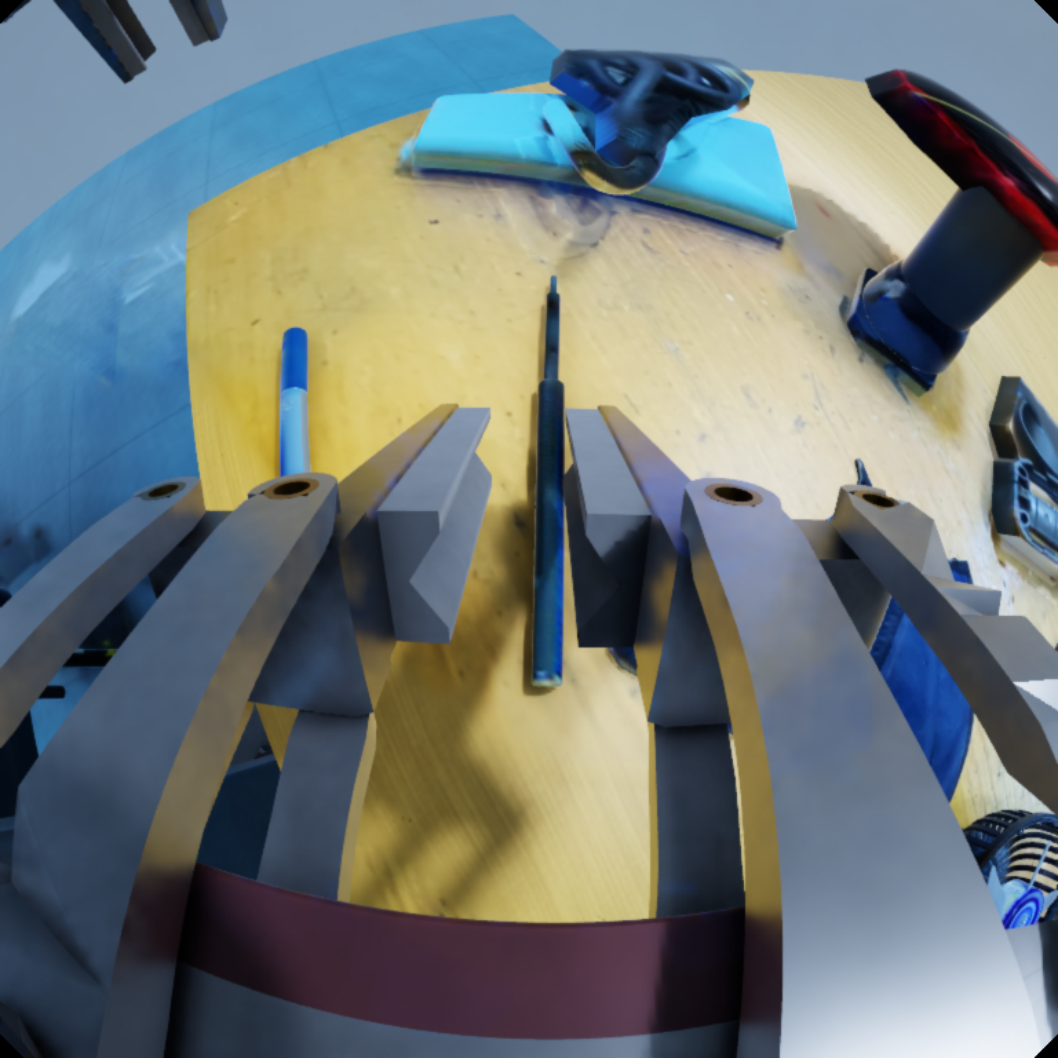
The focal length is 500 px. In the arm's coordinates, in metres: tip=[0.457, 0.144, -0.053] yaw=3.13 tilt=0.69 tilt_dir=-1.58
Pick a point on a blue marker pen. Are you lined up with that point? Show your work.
Blue marker pen: pixel (289, 361)
Going straight down, the gripper lands at: (530, 495)
Gap right in the picture ≈ -0.083 m
Gap up in the picture ≈ 0.045 m
Picture right, in the arm's axes = (cos(yaw), sin(yaw)) = (cos(3.13), sin(3.13)) = (-1.000, 0.012)
Picture up, in the arm's axes = (-sin(yaw), cos(yaw)) = (-0.012, -1.000)
Move = gap right × picture right + gap up × picture up = -0.083 × (-1.000, 0.012) + 0.045 × (-0.012, -1.000) = (0.082, -0.046) m
Goal = tip + move = (0.457, 0.144) + (0.082, -0.046) = (0.539, 0.098) m
Distance to move = √(0.082² + (-0.046)²) = 0.094 m
Lined up (within 0.02 m)? 0.094 ≥ 0.02, so no
